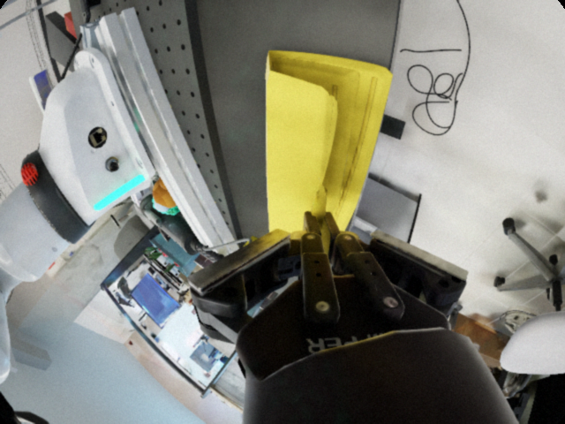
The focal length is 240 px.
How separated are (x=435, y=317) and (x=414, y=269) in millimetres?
35

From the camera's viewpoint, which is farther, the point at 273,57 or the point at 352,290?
the point at 273,57

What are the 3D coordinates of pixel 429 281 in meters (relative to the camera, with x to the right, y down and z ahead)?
(0.068, 0.032, 0.093)

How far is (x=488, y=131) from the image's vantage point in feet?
1.888

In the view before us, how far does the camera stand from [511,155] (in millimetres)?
558

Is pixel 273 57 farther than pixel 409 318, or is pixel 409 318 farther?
pixel 273 57

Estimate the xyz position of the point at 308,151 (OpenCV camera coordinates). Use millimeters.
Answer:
(16, -37, 141)

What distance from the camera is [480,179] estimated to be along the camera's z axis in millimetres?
699

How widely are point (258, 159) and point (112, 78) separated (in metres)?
0.178

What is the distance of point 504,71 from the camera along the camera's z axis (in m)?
0.418

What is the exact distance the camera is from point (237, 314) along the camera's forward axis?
0.276 ft

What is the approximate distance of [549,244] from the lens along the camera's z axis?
22.99 inches

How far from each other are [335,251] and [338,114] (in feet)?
0.299

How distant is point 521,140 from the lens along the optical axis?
1.648 ft

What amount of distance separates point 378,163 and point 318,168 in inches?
35.98

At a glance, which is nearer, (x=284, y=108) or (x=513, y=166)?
(x=284, y=108)

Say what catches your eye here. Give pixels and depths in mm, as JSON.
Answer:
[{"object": "yellow cloth", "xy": [322, 139], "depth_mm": 130}]

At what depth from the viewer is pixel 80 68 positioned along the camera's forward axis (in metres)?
0.167
